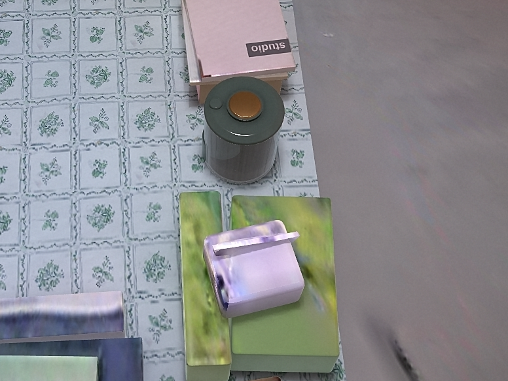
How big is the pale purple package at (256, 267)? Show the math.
Actual span ≈ 13.1 cm
Opposite edges: (209, 279), (295, 258)
Span in pixels = sqrt((295 - 209)^2 + (279 - 258)^2) = 89 px
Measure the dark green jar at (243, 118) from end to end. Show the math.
Actual span ≈ 18.5 cm
Opposite edges: (238, 183), (247, 76)
Span in pixels = sqrt((247 - 238)^2 + (183 - 76)^2) = 107 px
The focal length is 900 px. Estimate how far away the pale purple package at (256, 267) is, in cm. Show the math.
Depth = focal length * actual span / span in pixels = 900 * 13.1 / 89 = 132.5 cm
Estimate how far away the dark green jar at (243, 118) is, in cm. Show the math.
Depth = focal length * actual span / span in pixels = 900 * 18.5 / 107 = 155.6 cm
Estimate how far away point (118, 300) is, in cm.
137.7
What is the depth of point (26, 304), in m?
1.369
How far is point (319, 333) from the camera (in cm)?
133.6
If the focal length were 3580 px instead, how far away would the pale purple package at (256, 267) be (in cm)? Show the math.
Depth = focal length * actual span / span in pixels = 3580 * 13.1 / 89 = 526.9 cm
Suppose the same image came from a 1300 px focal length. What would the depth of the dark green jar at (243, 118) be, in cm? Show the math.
Depth = focal length * actual span / span in pixels = 1300 * 18.5 / 107 = 224.8 cm
